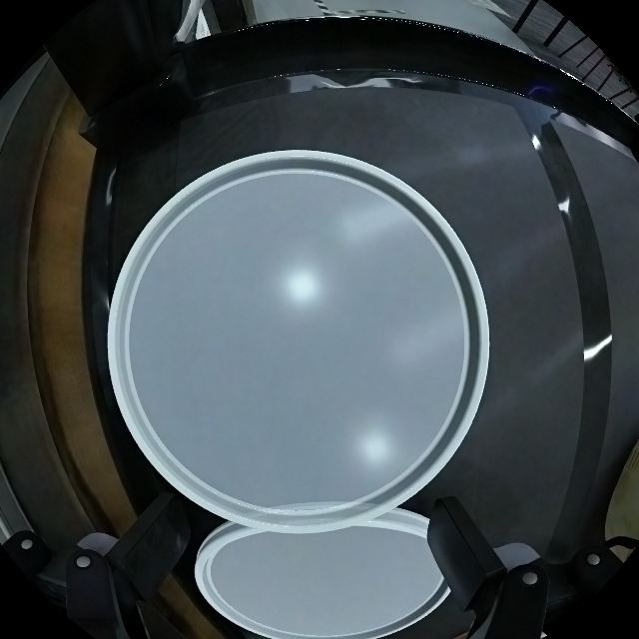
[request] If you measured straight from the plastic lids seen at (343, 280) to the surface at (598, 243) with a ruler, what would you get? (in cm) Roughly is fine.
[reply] Around 14 cm.
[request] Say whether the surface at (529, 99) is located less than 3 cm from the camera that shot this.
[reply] no
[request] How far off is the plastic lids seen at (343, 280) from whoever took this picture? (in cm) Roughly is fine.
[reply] About 7 cm from the camera.
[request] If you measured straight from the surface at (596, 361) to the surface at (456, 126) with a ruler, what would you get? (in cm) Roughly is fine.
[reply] I'd say 12 cm.
